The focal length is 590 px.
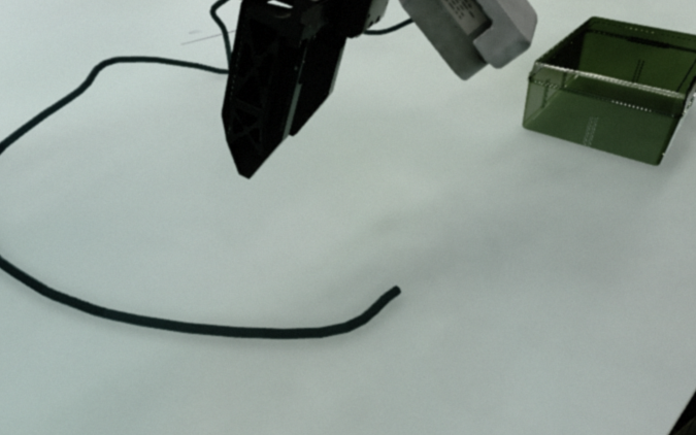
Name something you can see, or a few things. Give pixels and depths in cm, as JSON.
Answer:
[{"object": "translucent green plastic box", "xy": [635, 116], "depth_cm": 43.6}]

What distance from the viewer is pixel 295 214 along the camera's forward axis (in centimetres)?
38.9

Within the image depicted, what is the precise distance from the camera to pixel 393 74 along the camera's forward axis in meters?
0.593

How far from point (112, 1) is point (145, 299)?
1.956 ft

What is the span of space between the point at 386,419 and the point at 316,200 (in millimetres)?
178

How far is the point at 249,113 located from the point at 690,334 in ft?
0.824

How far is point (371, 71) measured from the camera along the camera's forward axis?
1.964ft

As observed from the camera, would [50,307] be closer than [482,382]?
No

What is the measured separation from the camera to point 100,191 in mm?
407

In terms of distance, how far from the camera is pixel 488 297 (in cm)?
32.8

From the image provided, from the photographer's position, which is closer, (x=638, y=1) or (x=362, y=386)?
(x=362, y=386)

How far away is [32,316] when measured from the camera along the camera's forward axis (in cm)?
30.8

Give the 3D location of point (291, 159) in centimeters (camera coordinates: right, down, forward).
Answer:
(-4.3, -4.4, 44.9)

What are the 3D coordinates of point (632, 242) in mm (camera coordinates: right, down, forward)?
(179, 16, 372)

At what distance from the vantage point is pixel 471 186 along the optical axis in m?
0.423

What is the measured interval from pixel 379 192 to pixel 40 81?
359 millimetres

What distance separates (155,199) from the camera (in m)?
0.400

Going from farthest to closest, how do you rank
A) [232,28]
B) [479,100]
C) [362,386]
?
1. [232,28]
2. [479,100]
3. [362,386]
